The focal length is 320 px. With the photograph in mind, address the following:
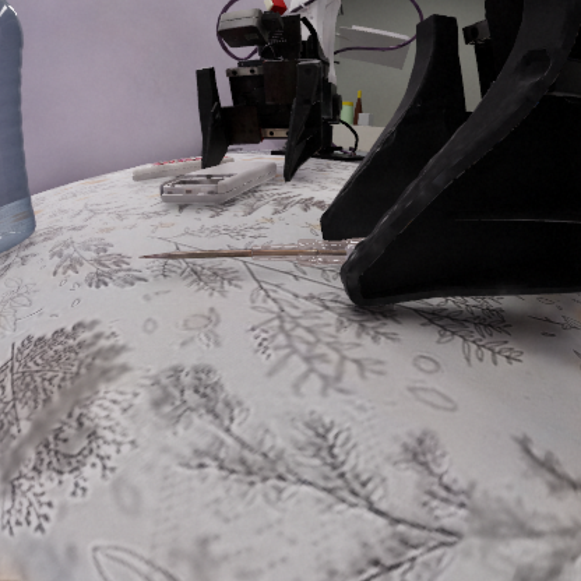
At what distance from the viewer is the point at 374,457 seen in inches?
1.94

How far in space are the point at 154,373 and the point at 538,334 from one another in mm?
111

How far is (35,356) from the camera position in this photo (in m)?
0.07

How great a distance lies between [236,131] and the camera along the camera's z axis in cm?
33.8

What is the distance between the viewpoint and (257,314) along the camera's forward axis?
91mm

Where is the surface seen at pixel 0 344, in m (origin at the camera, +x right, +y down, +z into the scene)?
(-0.097, 0.016, 0.075)

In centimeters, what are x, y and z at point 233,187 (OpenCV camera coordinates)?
(-4.1, -7.2, 21.4)

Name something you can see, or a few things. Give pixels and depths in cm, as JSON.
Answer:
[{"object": "white remote control", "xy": [175, 168], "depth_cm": 35.9}, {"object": "translucent screwdriver", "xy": [302, 250], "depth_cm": 10.9}]

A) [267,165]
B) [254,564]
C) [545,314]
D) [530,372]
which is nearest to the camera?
[254,564]

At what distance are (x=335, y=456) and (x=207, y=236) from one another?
12.6cm

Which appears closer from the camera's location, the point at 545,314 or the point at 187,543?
the point at 187,543

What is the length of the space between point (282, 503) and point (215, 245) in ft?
0.38

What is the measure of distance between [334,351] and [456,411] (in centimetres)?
3.2

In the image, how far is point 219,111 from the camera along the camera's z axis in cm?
31.1

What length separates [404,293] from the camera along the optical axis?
0.281 ft

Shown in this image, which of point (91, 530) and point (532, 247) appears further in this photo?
point (532, 247)

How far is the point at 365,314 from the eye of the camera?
90 millimetres

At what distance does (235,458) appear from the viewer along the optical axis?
50 mm
